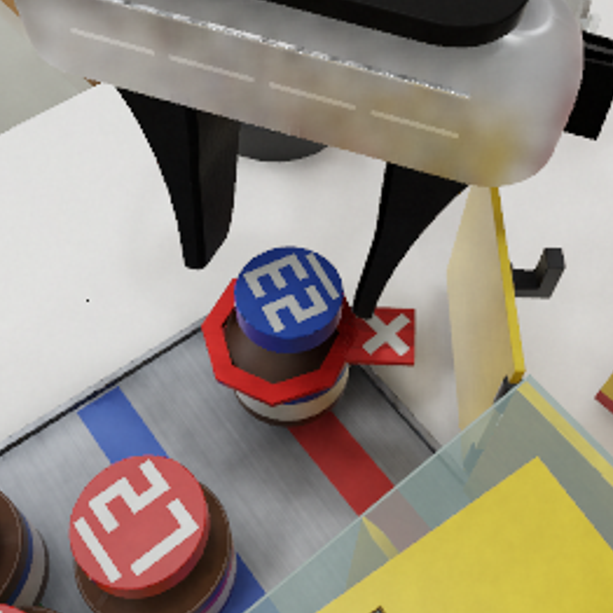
From where the camera stands, is the blue-topped cylinder @ 300,314 or the spot at 434,113 closer?
1. the blue-topped cylinder @ 300,314
2. the spot at 434,113
2. the spot at 434,113
Judging from the image, how far is the blue-topped cylinder @ 300,314 from the red octagonal ring @ 375,338?
1. 3 centimetres
2. 5 centimetres
3. 9 centimetres
4. 14 centimetres
1. 3 centimetres
Need the camera-distance difference: the red octagonal ring @ 375,338 minus the spot at 204,515.
1. 3 centimetres
2. 9 centimetres
3. 5 centimetres
3. 5 centimetres
What's the additional depth of the spot at 141,506 compared with the spot at 438,33?
1. 21 centimetres
2. 11 centimetres
2. 11 centimetres
Which of the two, the spot at 125,216 or the spot at 565,574, is further from the camera?
1. the spot at 565,574
2. the spot at 125,216
2. the spot at 125,216
how far apart the spot at 438,33 and the spot at 204,515
1. 48 centimetres
2. 8 centimetres
3. 15 centimetres
4. 27 centimetres
3. 15 centimetres
At what distance from the camera does the spot at 73,176 appear?
1. 135 centimetres
2. 34 centimetres
3. 68 centimetres
2. 34 centimetres
